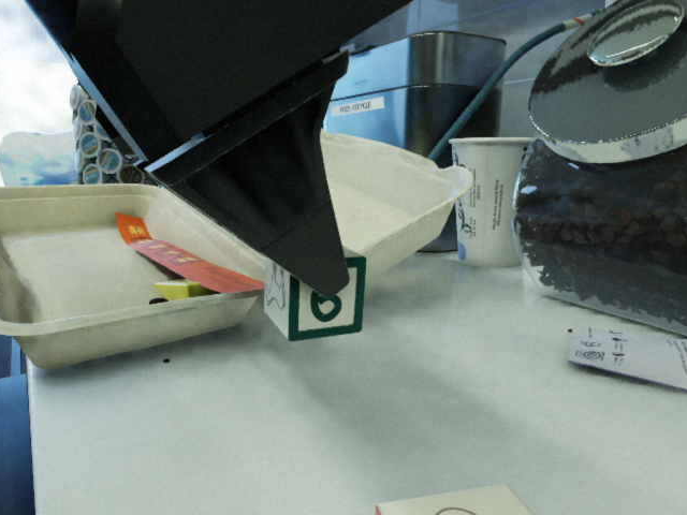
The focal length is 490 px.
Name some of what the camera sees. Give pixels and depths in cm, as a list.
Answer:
- orange strip (136, 230): 40.1 cm
- cable (578, 21): 50.4 cm

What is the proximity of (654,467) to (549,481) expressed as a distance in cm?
3.9

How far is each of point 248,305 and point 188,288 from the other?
0.112 ft

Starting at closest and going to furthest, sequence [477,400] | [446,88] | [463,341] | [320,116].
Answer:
[320,116] → [477,400] → [463,341] → [446,88]

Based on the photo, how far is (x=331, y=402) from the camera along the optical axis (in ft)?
0.67

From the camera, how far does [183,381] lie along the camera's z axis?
0.22 metres

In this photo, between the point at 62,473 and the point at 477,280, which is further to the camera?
the point at 477,280

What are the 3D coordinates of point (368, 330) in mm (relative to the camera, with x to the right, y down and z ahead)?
(15, 43, 287)

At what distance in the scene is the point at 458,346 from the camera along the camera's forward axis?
266 mm

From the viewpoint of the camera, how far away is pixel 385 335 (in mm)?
280

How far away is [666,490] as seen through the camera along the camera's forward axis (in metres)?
0.15

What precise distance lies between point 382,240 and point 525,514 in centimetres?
21.2

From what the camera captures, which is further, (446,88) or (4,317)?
(446,88)

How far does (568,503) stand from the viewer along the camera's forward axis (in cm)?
14.6

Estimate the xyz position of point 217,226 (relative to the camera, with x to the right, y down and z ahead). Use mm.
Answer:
(-91, -22, 353)

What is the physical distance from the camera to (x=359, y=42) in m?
0.99

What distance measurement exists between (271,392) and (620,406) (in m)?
0.15

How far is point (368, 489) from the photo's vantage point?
15.1 centimetres
